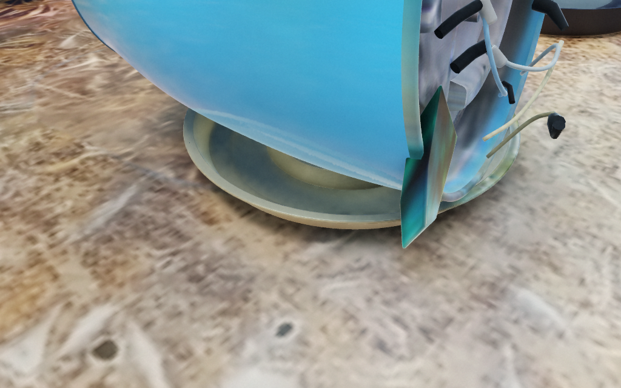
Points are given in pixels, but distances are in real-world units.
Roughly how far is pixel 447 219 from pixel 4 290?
0.557 feet

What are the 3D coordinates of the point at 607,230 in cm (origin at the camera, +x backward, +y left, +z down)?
(-21.0, -11.8, 1.5)

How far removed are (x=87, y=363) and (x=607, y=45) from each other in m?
0.349

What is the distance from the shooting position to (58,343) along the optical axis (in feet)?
0.568

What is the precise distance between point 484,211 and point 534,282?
3.9 centimetres

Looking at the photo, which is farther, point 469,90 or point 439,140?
point 469,90

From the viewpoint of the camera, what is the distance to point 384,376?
0.162 m

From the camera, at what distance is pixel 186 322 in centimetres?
17.9

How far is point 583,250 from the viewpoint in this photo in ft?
0.663

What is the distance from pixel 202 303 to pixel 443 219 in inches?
3.99

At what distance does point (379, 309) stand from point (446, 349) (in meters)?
0.025

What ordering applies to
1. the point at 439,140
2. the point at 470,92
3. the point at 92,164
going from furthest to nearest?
the point at 92,164
the point at 470,92
the point at 439,140

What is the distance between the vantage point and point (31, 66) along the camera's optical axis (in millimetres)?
332

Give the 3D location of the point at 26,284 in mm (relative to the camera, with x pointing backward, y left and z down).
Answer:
(-193, 103, 33)

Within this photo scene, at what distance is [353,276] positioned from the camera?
0.635 feet

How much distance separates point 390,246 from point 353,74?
3.51 inches

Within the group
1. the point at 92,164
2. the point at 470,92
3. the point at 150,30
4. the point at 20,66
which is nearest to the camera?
the point at 150,30

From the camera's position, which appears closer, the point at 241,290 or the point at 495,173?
the point at 241,290

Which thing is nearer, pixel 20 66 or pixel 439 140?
pixel 439 140

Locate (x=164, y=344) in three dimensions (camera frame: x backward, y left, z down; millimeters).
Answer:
(-172, 47, 49)

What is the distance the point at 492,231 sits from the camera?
211 millimetres

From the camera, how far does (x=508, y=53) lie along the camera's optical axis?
245 mm

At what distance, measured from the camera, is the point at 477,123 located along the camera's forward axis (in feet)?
0.781
